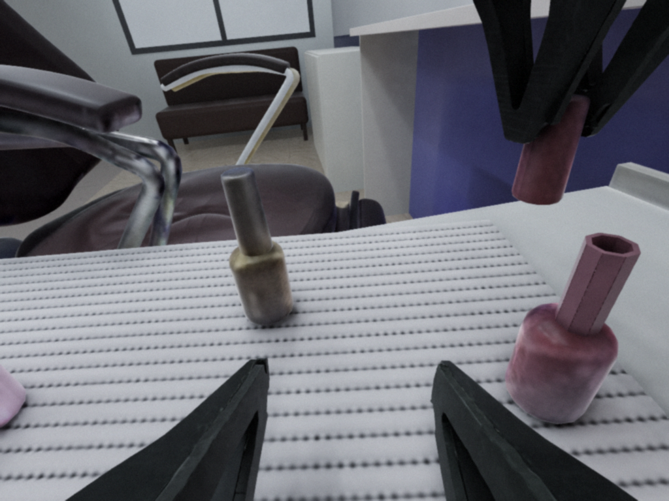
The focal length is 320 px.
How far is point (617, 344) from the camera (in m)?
0.100
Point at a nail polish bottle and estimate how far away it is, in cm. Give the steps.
Pixel: (266, 282)
Endpoints: (236, 289), (289, 278)
Size in the image = sqrt((289 - 236)^2 + (289 - 278)^2) = 54 px
Real size ≈ 2.6 cm
Depth = focal length * real size / size in the image = 320 * 2.6 / 54 = 15.4 cm
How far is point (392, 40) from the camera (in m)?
1.370
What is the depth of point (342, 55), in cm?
173.7
